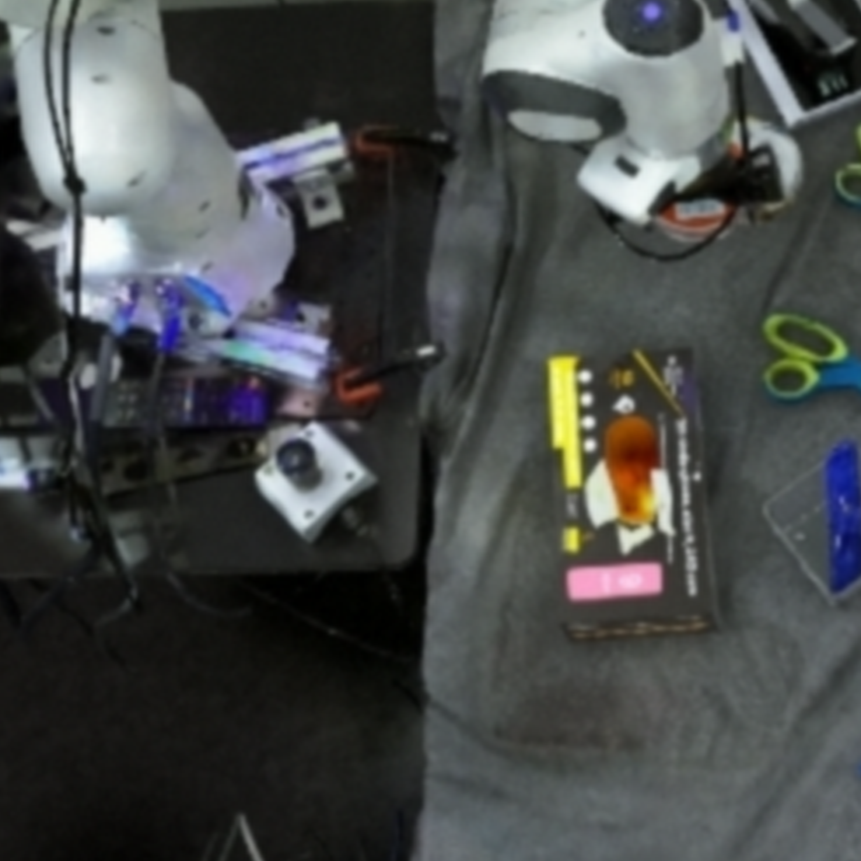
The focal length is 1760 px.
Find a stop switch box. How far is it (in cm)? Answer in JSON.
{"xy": [313, 460], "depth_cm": 150.9}
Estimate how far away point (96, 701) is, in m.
2.287
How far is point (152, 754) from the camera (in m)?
2.251
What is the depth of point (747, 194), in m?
1.487
